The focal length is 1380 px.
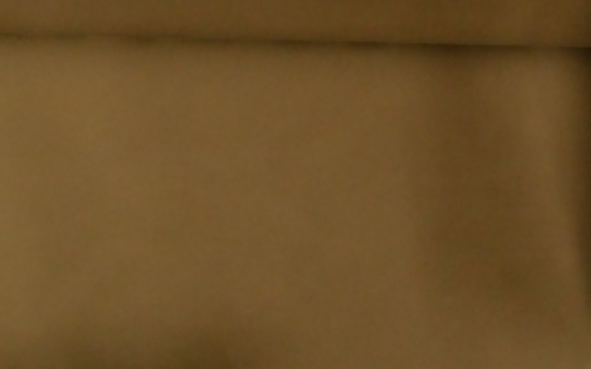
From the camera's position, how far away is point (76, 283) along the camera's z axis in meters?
0.251

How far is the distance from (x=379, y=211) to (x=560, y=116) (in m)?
0.037

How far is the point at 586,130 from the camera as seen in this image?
0.243 meters

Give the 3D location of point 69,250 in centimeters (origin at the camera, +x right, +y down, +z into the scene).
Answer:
(-4.1, 1.2, 25.2)

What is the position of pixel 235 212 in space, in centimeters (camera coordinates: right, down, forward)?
(-1.1, 0.5, 24.9)

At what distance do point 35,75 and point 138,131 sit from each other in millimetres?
22

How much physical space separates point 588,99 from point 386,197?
40 mm

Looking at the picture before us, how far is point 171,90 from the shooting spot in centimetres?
25.5

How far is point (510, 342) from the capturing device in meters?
0.238

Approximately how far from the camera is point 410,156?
9.72 inches

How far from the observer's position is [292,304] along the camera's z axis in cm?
24.5

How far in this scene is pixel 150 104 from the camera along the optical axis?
0.255m

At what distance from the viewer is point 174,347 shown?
9.70 inches

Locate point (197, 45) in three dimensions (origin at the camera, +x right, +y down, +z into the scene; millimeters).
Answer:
(-18, -25, 256)

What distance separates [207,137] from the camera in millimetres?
253
